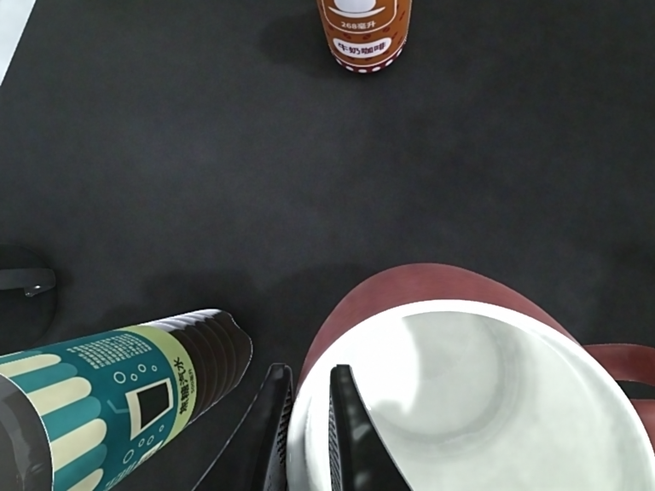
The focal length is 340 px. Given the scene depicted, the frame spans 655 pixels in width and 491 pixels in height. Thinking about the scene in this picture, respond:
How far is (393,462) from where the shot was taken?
65mm

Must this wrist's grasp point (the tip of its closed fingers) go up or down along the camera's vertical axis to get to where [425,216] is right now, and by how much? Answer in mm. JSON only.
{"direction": "up", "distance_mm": 64}

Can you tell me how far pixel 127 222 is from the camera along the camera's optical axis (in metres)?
0.28

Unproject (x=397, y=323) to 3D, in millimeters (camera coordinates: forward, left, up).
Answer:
(157, -33, -36)

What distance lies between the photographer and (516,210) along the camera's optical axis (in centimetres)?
22.8

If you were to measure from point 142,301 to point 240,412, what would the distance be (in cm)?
11.7

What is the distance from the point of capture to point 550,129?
227 mm

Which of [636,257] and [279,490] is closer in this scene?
[279,490]

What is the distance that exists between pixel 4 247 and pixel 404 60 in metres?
0.34

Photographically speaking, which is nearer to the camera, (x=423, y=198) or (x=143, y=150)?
(x=423, y=198)

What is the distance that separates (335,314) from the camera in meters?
0.10

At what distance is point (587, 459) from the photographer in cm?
9.2

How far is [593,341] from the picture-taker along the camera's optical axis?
0.706 ft

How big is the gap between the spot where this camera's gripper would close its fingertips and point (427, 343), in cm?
7.2

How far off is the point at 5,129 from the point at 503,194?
42.2 centimetres

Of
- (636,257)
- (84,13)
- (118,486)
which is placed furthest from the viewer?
(84,13)

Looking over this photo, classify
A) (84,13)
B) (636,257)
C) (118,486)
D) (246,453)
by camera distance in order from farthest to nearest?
(84,13)
(118,486)
(636,257)
(246,453)

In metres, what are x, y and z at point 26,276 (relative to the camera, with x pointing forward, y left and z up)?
(0.228, 0.204, -0.021)

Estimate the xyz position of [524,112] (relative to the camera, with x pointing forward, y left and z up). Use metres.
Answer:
(0.231, -0.135, 0.091)

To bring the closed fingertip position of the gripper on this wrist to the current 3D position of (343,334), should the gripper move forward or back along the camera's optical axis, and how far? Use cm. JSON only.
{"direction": "back", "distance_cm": 2.2}

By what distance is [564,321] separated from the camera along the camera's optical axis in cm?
21.9

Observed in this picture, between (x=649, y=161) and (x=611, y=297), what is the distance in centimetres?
9.0

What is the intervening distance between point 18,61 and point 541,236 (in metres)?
0.46

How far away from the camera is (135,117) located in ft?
0.93

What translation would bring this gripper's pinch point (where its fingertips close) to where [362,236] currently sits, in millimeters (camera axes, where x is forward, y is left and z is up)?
(141, -30, 50)

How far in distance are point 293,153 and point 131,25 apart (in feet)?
0.61

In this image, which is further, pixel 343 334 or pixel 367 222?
pixel 367 222
